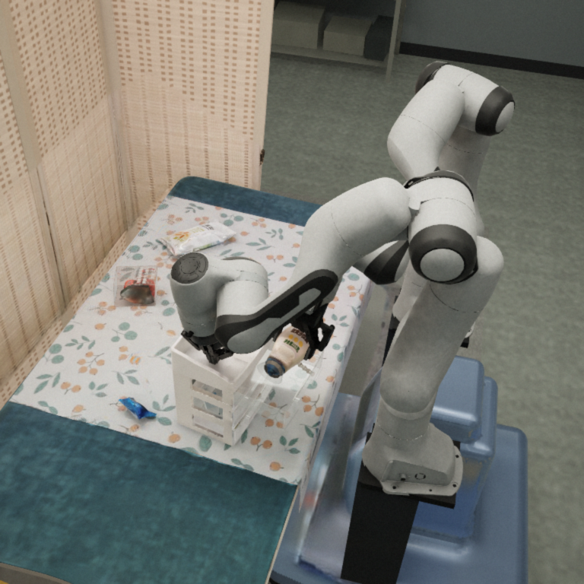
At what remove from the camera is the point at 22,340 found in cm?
217.9

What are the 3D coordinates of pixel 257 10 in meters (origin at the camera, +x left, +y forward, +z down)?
(0.100, 2.130, -0.812)

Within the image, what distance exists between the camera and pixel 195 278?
1.31 meters

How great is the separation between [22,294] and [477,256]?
1.40 meters

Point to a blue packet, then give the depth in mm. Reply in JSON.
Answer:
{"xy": [138, 410], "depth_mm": 1705}

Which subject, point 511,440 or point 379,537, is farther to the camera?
point 511,440

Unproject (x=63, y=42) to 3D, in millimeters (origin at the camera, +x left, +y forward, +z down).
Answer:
(628, 2031, -684)

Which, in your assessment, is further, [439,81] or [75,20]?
[75,20]

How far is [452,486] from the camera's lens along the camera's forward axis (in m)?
1.61

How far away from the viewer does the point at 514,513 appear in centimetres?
208.8

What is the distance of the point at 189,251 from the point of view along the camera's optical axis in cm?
218.1

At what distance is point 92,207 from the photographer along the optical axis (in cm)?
240.9

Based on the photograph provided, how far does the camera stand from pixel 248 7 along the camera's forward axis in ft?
6.99

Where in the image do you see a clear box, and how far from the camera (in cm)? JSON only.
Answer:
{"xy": [138, 284], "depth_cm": 196.3}

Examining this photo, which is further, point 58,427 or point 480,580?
point 480,580

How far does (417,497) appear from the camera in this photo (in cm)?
159.2

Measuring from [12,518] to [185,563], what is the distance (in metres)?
0.37

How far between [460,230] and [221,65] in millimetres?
1357

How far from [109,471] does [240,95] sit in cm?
124.6
